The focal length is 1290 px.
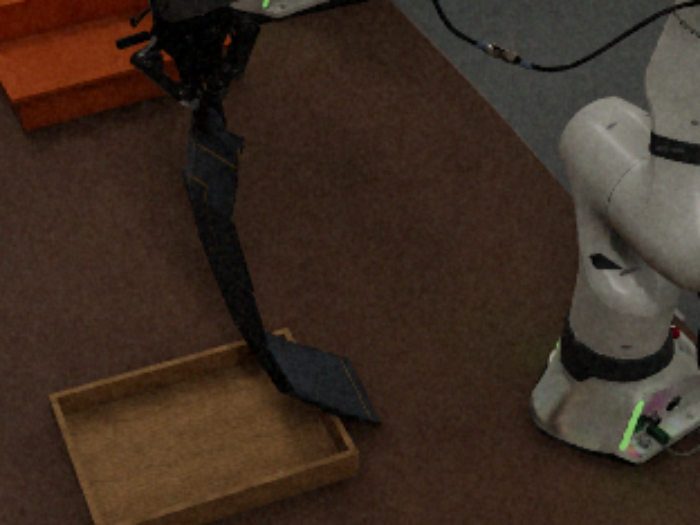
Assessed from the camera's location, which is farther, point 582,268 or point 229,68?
point 582,268

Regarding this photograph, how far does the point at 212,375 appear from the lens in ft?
5.22

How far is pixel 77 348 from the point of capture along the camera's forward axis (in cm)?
162.1

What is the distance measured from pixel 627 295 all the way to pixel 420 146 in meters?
0.64

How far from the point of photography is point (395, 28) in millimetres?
2211

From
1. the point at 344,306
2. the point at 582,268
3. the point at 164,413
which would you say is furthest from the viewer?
the point at 344,306

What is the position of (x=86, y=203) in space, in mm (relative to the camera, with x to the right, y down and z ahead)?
(-377, -85, 1834)

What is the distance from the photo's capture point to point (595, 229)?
1.38 meters

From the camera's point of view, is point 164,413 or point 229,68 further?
point 164,413

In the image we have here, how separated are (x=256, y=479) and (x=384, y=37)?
96.4 centimetres

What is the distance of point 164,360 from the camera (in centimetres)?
161.4

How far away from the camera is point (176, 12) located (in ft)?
3.63

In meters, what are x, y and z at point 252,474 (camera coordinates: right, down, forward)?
(-0.112, 0.243, 1.481)

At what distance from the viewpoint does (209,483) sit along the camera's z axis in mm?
1469

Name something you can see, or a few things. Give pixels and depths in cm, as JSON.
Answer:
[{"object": "denim trousers", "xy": [218, 236], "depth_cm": 131.5}, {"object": "box", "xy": [151, 429], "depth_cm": 152.3}]

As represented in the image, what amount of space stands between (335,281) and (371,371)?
0.553 ft

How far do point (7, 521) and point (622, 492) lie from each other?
2.281 feet

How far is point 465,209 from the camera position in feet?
6.09
